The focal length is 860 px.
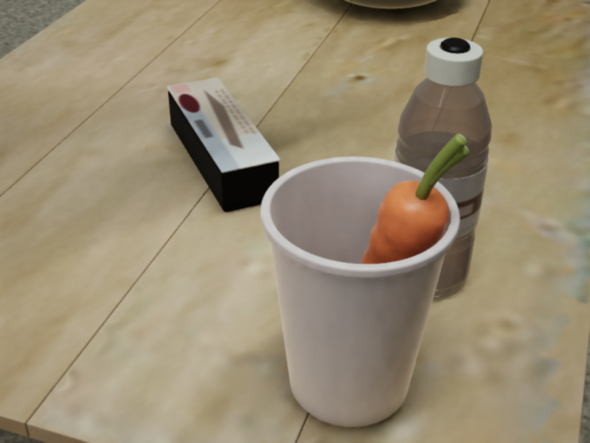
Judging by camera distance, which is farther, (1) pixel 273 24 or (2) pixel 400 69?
(1) pixel 273 24

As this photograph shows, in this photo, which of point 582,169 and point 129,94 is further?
point 129,94

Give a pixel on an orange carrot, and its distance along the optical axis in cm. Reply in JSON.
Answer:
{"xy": [402, 217], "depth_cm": 42.4}

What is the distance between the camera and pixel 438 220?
16.74 inches

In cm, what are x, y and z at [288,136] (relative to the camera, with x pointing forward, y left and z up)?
(76.2, 0.6, 7.5)

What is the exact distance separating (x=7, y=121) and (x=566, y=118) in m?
0.512

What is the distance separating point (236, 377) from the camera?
52.5 centimetres

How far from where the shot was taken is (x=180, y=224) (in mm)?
654

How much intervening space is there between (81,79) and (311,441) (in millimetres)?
501

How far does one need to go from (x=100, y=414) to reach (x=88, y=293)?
11.2 cm

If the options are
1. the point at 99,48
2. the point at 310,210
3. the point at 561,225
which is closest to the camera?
the point at 310,210

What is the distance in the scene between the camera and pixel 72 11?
3.247 ft

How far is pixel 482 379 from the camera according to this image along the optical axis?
525 millimetres

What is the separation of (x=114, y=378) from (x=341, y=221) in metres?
0.168

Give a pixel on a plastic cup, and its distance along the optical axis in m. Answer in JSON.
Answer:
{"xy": [337, 324], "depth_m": 0.436}

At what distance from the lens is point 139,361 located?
0.535m

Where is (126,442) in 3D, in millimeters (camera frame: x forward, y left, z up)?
(483, 95, -124)

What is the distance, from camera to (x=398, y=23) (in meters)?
0.970

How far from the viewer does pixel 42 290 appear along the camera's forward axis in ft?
1.934
